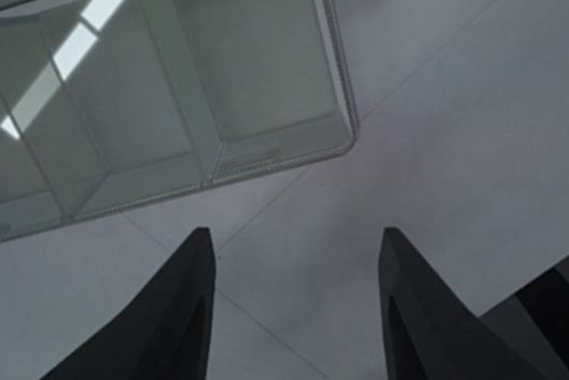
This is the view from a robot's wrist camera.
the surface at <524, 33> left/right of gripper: right
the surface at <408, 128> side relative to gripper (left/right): right
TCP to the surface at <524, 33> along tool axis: 4 inches
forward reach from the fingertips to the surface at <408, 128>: 3 inches
